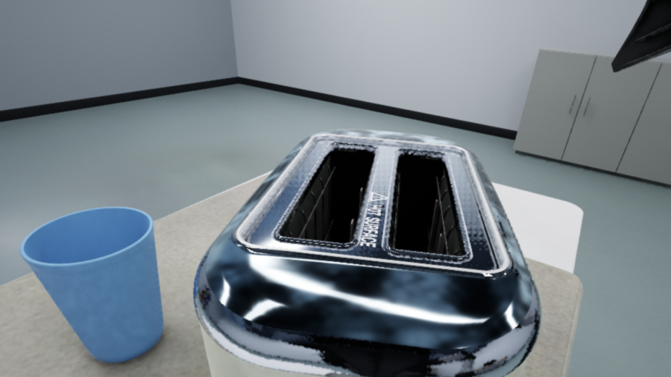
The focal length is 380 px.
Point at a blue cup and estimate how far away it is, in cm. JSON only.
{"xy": [93, 270], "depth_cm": 25.2}
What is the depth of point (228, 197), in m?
0.58
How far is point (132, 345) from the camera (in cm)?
30.3
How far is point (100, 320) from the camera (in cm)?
27.6
